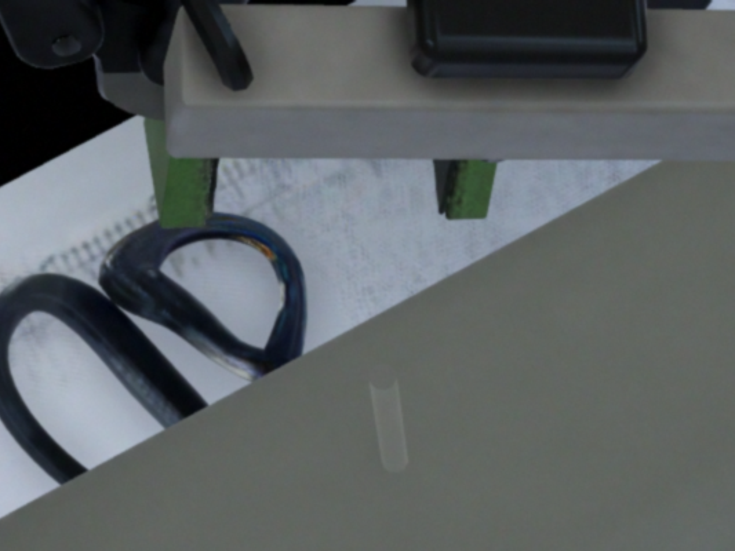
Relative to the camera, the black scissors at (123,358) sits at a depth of 0.926 m.
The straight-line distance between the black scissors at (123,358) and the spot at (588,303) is 0.283 m.
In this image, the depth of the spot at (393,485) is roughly 0.653 m.
